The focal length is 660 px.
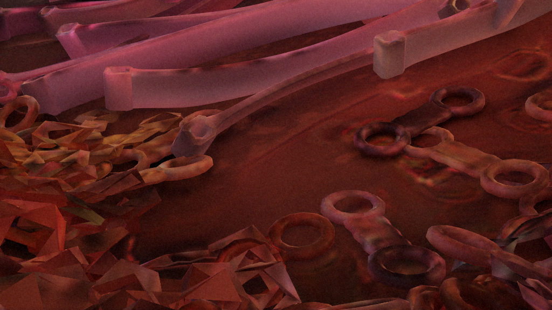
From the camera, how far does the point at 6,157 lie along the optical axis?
0.565ft

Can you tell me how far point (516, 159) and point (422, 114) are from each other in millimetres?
44

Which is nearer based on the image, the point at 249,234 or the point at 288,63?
the point at 249,234

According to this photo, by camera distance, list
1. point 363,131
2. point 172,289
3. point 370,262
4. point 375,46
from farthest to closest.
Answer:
point 375,46, point 363,131, point 370,262, point 172,289

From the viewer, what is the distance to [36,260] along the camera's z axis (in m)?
0.141

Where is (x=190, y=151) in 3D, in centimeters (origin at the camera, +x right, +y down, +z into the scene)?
(-3.0, -0.1, 23.6)

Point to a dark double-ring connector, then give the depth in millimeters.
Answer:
(426, 112), 249 millimeters

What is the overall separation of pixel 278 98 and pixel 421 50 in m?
0.066

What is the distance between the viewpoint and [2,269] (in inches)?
5.34

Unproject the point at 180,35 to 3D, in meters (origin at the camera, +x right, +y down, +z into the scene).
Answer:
(-0.042, -0.052, 0.287)

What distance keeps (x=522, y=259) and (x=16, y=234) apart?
0.425 ft

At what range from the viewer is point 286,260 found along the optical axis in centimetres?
19.3

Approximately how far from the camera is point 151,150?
248 mm

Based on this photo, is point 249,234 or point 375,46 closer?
point 249,234

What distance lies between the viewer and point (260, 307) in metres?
0.174

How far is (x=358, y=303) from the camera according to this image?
142 millimetres

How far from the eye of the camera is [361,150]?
0.235m

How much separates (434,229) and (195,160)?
0.097 meters
